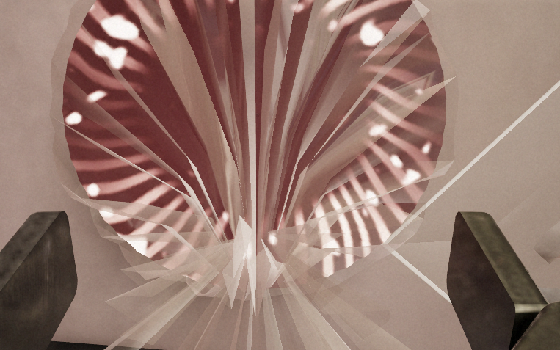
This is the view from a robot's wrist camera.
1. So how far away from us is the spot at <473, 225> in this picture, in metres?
0.120 metres
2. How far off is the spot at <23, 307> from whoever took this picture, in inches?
4.2 inches
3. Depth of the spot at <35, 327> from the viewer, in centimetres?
11.2 centimetres
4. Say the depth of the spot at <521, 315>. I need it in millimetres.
94 millimetres
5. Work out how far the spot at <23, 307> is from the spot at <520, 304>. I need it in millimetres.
88 millimetres
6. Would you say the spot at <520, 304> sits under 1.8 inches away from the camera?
No
